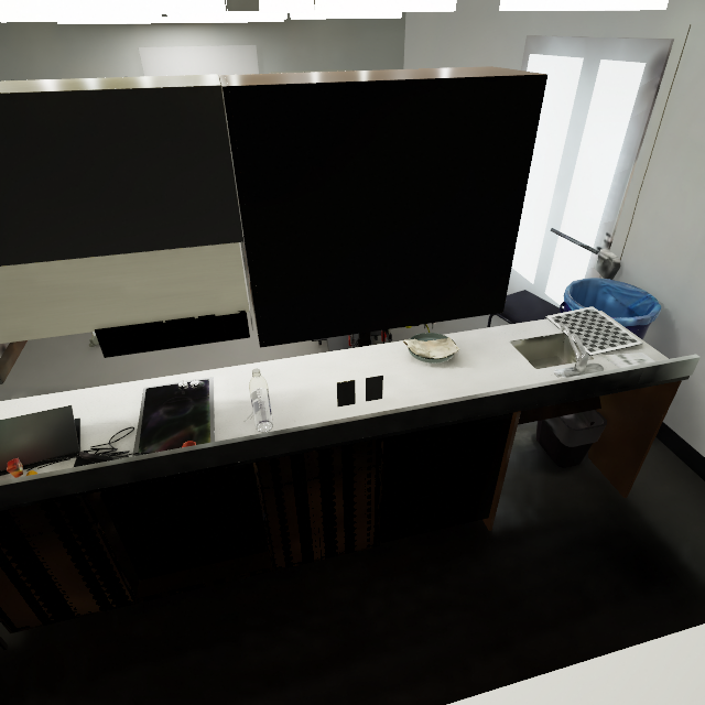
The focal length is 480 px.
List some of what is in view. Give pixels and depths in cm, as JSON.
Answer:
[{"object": "water bottle", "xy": [261, 405], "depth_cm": 189.2}, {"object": "cloth", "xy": [446, 348], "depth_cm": 240.9}]

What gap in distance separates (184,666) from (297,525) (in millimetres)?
735

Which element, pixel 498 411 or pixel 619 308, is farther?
pixel 619 308

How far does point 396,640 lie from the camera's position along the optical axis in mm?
2121

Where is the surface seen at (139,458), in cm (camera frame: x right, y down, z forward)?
(-76.5, 38.2, 172.7)

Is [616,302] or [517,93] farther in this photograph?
[616,302]

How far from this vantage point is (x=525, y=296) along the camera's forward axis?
3.789 m

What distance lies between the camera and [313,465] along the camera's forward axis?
1983mm

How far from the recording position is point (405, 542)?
8.274ft

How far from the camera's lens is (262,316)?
154.2 centimetres

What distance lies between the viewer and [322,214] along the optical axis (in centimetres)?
140.8

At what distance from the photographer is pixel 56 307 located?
1365 millimetres

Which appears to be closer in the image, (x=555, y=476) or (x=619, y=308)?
(x=555, y=476)

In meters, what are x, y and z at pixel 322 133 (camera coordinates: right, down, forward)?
(-0.081, -0.586, 1.288)

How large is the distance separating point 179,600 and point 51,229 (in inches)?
71.46

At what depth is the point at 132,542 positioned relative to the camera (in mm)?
2076

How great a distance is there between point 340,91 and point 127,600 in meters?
2.226

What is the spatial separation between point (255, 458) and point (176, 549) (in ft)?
2.312
